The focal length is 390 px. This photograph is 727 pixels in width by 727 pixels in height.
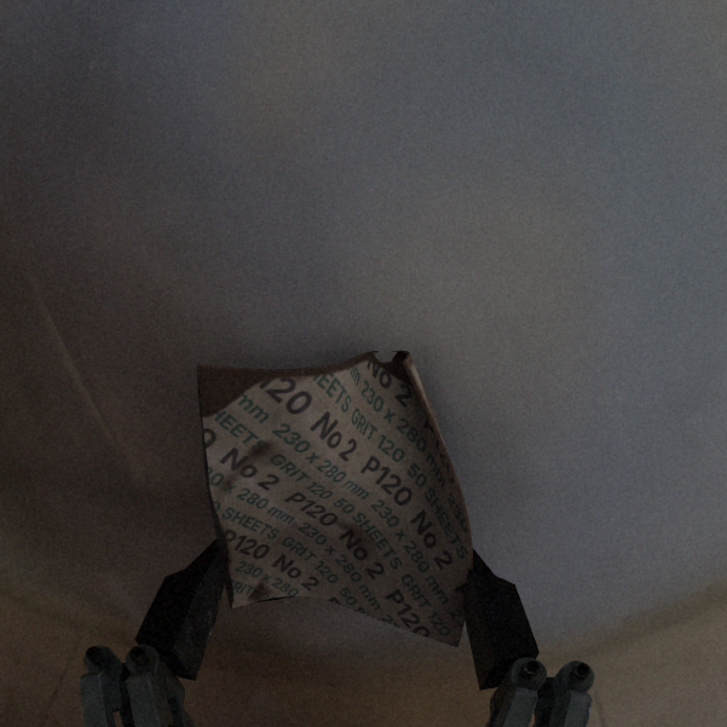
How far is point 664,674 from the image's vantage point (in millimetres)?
164

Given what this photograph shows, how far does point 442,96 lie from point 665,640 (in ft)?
1.302

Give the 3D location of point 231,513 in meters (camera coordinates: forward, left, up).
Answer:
(0.118, 0.044, -0.050)

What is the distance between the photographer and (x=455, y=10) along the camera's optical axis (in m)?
0.080

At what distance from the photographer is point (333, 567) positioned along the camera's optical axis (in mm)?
138

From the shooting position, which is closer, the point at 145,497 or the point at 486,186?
the point at 486,186

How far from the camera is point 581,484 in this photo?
0.151 metres

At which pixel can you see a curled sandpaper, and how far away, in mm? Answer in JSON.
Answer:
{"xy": [391, 546], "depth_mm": 130}

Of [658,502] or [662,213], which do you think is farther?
[658,502]

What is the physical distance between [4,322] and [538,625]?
0.361m

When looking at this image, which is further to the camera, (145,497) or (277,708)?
(277,708)

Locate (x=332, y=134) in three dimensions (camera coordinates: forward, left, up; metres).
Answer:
(0.098, 0.009, 0.066)

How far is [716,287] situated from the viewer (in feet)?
0.365

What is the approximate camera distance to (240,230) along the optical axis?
11.0 cm

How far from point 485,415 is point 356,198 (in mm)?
87

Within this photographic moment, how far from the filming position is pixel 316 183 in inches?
4.10

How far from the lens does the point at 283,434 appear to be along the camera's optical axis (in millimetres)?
107

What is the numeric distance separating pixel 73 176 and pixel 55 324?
2.37 inches
